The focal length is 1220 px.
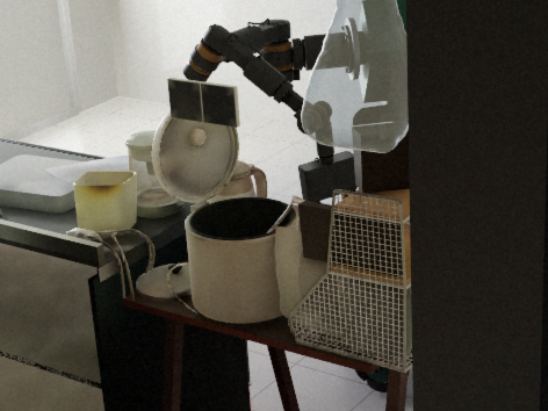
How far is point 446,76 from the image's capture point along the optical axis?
2.206m

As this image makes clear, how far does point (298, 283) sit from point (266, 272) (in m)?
0.114

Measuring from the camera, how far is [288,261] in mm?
2643

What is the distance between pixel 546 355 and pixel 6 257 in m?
2.028

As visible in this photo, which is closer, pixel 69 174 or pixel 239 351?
pixel 69 174

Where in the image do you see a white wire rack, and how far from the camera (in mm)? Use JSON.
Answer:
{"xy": [386, 209], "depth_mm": 2451}

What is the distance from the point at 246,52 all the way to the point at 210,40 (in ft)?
0.302

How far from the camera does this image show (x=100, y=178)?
313.7cm

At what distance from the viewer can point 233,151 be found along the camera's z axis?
115.15 inches

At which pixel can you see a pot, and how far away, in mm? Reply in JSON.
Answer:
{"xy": [261, 211], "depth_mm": 2904}

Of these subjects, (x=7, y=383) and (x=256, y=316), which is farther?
(x=7, y=383)

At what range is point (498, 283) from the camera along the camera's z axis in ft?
7.531

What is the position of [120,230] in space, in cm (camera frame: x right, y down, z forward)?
(-38.2, 6.2, 302.2)

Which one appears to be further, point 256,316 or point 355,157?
point 256,316

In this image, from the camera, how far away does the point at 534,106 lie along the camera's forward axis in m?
2.131

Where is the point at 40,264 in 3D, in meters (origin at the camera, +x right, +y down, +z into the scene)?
(-0.725, 0.182, 3.760)

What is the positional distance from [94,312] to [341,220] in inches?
30.48

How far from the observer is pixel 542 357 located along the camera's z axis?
7.567 feet

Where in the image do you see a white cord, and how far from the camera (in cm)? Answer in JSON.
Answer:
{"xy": [91, 233], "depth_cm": 299.2}

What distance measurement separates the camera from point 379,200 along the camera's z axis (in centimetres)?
249.9
